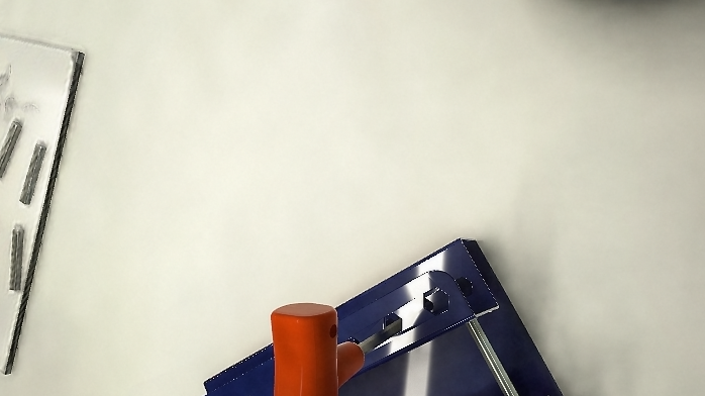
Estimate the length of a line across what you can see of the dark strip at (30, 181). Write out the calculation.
Real size ~ 5.6 cm
Opposite edges: (24, 203), (41, 145)
Apparent size = sqrt((41 - 24)**2 + (203 - 145)**2) = 60 px
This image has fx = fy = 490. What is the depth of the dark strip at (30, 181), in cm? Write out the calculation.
Depth = focal length * real size / apparent size = 490 * 5.6 / 60 = 45.7 cm
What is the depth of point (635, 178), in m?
0.24
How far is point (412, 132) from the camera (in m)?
0.29
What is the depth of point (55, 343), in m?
0.43
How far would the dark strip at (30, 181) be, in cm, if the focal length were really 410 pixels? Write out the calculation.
Depth = focal length * real size / apparent size = 410 * 5.6 / 60 = 38.3 cm
